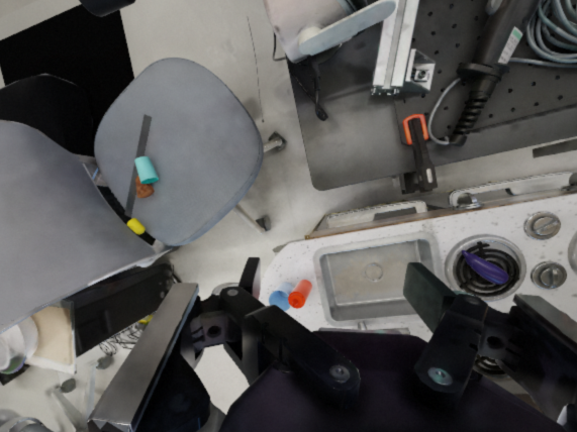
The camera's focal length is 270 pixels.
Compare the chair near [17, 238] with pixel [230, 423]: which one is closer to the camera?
That's pixel [230, 423].
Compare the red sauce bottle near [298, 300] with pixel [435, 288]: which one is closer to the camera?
That's pixel [435, 288].
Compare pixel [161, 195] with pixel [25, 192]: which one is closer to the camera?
That's pixel [25, 192].
